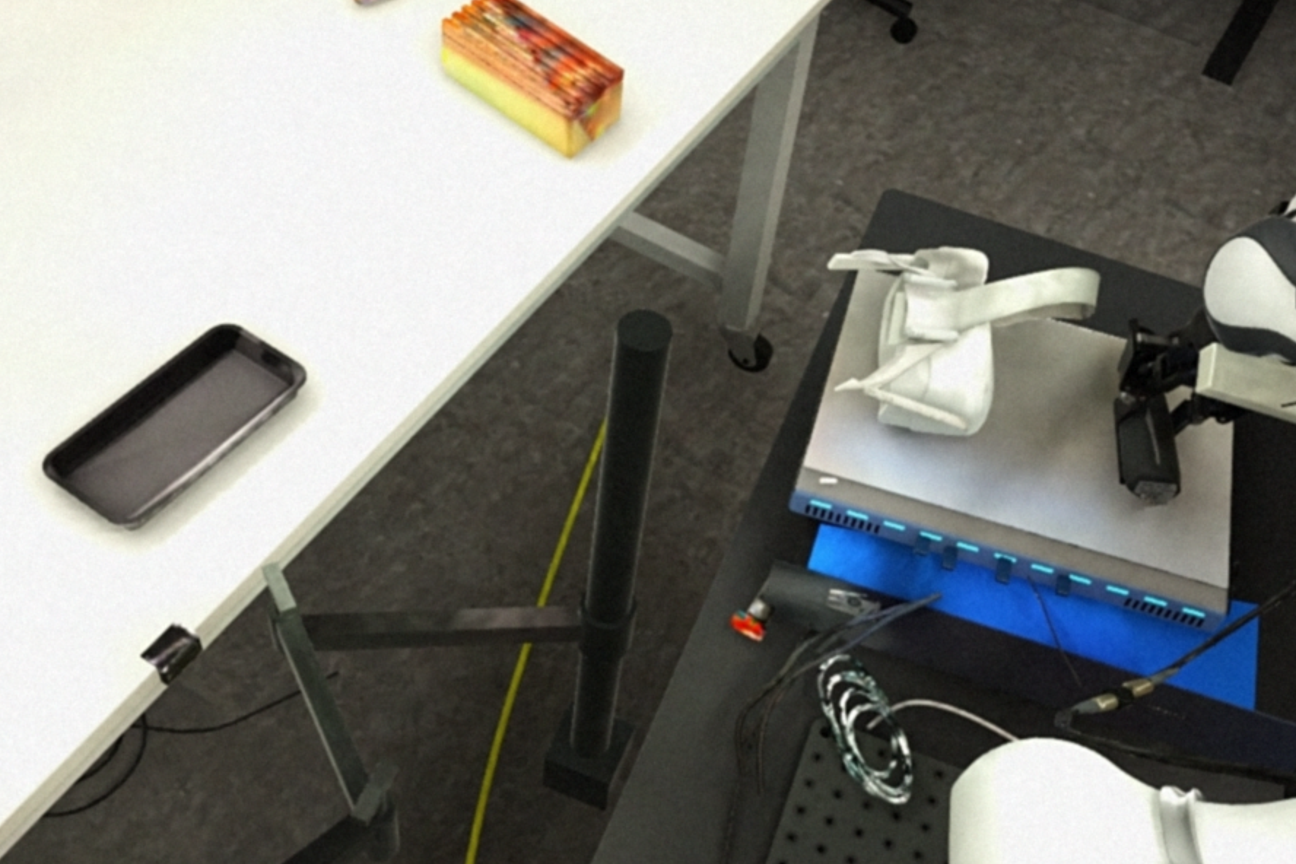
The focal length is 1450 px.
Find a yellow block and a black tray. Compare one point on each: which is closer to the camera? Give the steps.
Yellow block: pixel (580, 133), depth ≈ 166.8 cm
Black tray: pixel (139, 425), depth ≈ 137.1 cm
Compare the depths: 137.1 < 166.8
Closer: black tray
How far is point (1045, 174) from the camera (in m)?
2.986
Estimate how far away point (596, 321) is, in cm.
259.0
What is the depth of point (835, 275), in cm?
272.9
